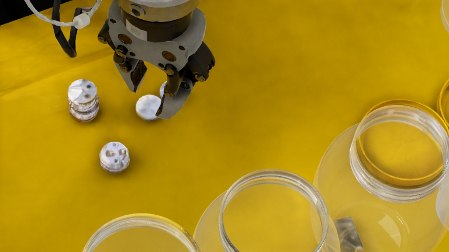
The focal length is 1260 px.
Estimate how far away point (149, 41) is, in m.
1.010
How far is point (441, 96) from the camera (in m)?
1.170
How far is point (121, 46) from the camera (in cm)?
103.0
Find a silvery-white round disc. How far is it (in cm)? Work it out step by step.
Position in the image: (111, 157)
Opposite edges: (99, 155), (129, 155)
Apparent size = 129 - 99 = 30 px
Physical size ≈ 2.6 cm
Depth = focal length · physical size / apparent size = 1260 · 2.6 / 30 = 109.2 cm
